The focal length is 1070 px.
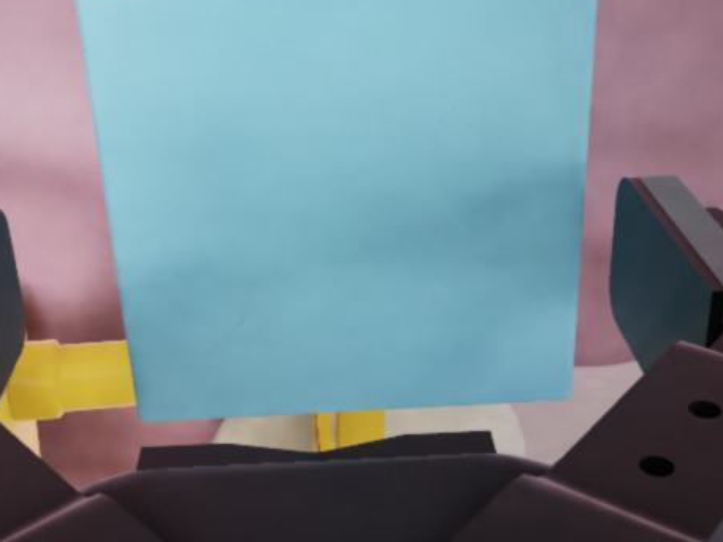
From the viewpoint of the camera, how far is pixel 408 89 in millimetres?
149

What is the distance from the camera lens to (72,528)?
70 mm

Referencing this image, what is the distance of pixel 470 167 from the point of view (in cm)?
15.5

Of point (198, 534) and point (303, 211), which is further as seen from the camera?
point (303, 211)

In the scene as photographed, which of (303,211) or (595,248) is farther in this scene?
(595,248)

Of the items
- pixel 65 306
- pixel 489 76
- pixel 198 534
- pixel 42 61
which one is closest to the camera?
pixel 198 534

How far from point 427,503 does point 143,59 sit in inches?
3.33

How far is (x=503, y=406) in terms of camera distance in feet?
0.827

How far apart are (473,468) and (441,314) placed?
78 millimetres

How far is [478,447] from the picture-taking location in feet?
0.304

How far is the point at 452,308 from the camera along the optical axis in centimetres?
16.5

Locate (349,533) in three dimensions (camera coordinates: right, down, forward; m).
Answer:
(-0.001, 0.020, 0.081)

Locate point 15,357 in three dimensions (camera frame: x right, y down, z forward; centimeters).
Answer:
(-4.9, 1.2, 14.8)

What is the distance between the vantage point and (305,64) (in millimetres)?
147

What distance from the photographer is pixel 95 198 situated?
0.229m

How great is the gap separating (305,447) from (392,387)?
8.8 centimetres

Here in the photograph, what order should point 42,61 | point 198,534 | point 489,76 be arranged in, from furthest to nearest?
point 42,61
point 489,76
point 198,534

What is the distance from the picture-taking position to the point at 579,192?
0.158 m

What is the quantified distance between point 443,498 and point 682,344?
1.02 inches

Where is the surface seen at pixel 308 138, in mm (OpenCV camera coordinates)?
(-8, -19, 152)

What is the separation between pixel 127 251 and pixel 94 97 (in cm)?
2.4

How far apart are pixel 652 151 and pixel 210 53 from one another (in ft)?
0.392

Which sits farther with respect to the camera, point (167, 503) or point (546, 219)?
point (546, 219)
